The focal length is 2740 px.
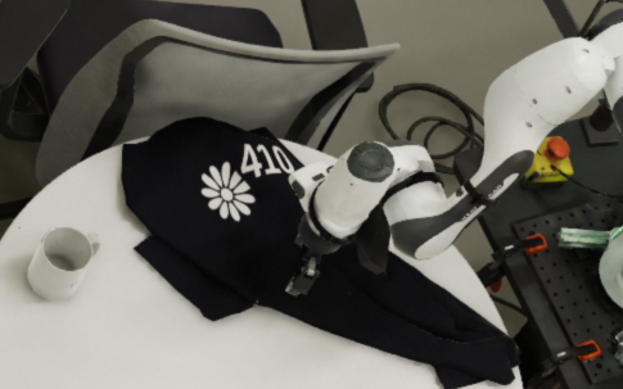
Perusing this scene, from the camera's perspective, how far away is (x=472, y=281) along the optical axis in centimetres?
452.7

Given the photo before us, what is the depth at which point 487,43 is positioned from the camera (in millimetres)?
5752

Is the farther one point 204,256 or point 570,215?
point 570,215

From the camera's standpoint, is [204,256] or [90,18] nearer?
[204,256]

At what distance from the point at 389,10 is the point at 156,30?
5.141 feet

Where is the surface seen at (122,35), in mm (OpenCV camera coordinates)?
(-296, -250, 4299)

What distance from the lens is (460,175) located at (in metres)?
4.620

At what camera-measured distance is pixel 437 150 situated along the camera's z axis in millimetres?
5572

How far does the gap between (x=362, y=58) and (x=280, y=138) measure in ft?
1.496

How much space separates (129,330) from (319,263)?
31.4 centimetres

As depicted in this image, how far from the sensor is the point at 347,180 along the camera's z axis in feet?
13.379

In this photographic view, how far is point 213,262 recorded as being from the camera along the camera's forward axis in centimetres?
435.6

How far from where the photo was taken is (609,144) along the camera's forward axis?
474.2 centimetres

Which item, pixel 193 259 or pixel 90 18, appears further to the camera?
pixel 90 18

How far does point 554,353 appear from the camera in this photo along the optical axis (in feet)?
14.575

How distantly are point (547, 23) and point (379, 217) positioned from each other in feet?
5.518

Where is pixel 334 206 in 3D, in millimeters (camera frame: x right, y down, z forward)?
(35, 17, 4129)
